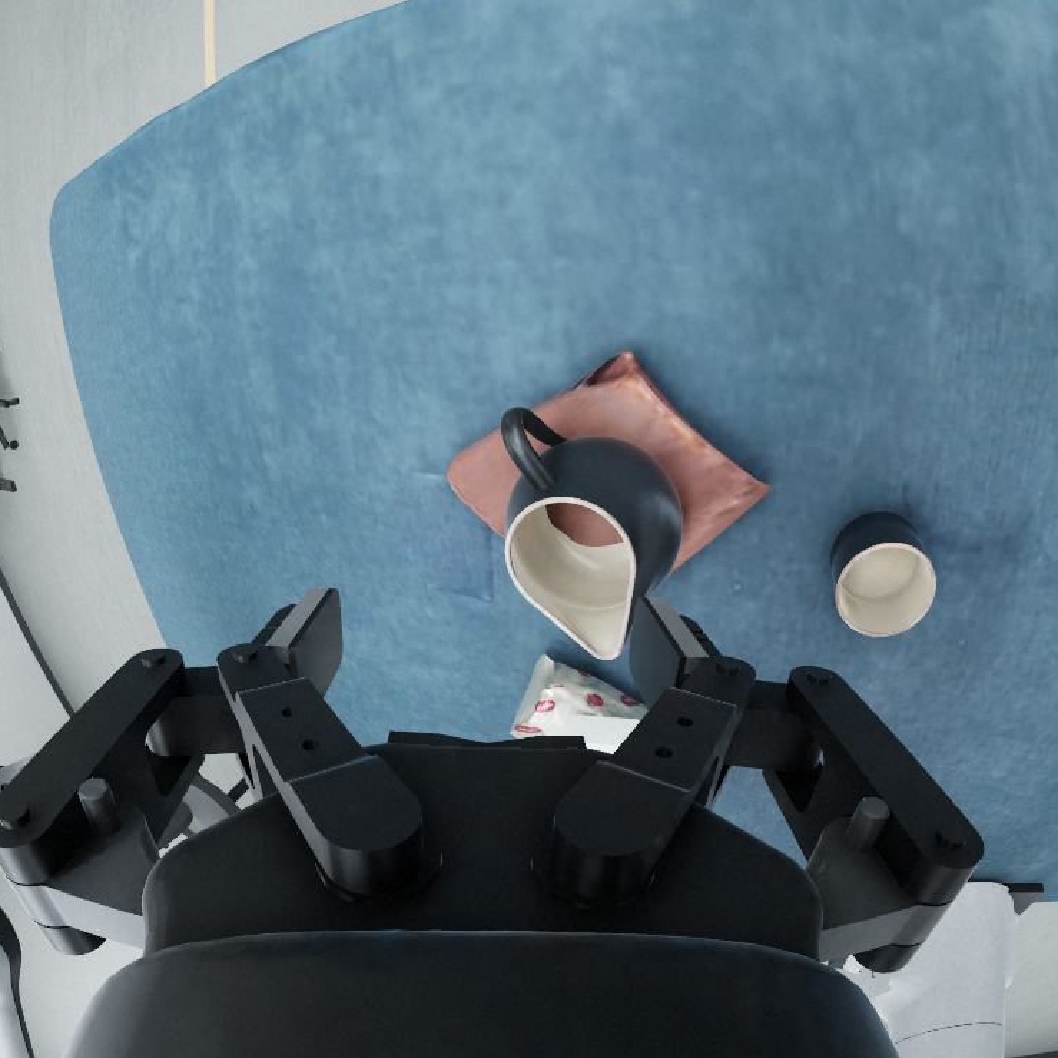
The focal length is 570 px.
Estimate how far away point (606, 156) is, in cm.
25.0
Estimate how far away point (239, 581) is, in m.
0.55
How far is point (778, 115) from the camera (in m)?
0.20
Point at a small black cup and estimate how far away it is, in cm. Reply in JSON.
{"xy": [881, 596], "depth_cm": 27.5}
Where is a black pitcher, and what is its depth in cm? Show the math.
Pixel: (566, 471)
Opposite edges: (546, 615), (605, 436)
Span in pixels = sqrt((605 - 546)^2 + (615 - 436)^2) = 188 px
Real span ≈ 9.0 cm
Depth = focal length * real span / span in pixels = 570 * 9.0 / 188 = 27.3 cm
